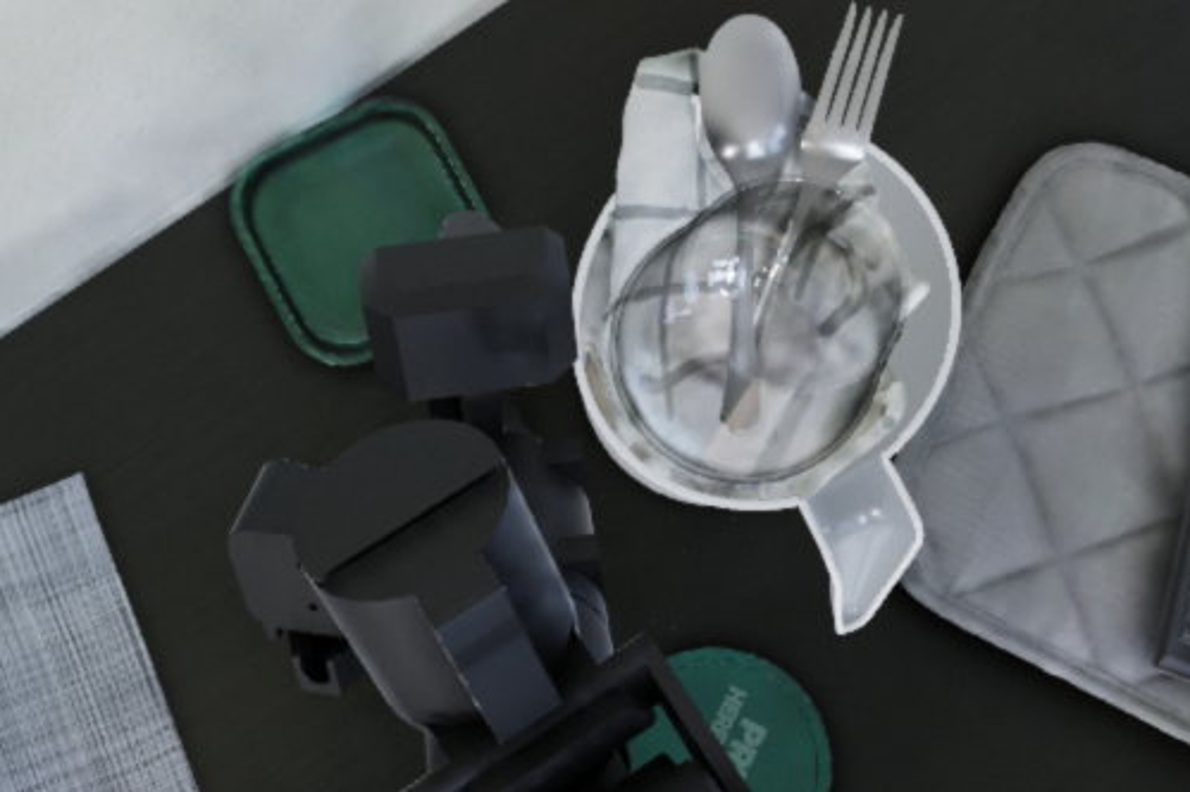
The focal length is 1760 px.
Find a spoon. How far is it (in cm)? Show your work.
Position in the image: (766, 115)
Edges: (699, 100), (800, 100)
Apparent span = 800 − 699 = 101 px
True span ≈ 3.4 cm
Depth = focal length × true span ÷ apparent span = 1760 × 3.4 ÷ 101 = 59.2 cm
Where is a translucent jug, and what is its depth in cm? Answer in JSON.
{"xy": [850, 511], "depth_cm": 58.6}
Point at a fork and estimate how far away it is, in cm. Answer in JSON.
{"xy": [831, 158], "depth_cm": 58.9}
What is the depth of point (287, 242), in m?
0.69
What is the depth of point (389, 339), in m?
0.52
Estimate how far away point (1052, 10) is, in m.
0.74
